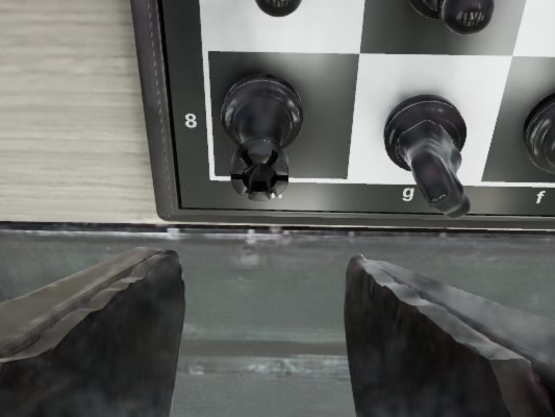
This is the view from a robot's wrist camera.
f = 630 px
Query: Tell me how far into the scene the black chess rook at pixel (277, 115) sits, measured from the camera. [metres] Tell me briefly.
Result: About 0.131 meters.
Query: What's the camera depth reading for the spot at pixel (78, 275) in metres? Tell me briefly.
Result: 0.071 meters.
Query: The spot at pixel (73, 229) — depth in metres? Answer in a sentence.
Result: It's roughly 0.182 meters from the lens.
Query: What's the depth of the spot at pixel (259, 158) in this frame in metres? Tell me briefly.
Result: Roughly 0.117 meters.
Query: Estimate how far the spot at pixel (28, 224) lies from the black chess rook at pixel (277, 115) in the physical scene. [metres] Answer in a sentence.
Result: I get 0.091 meters.
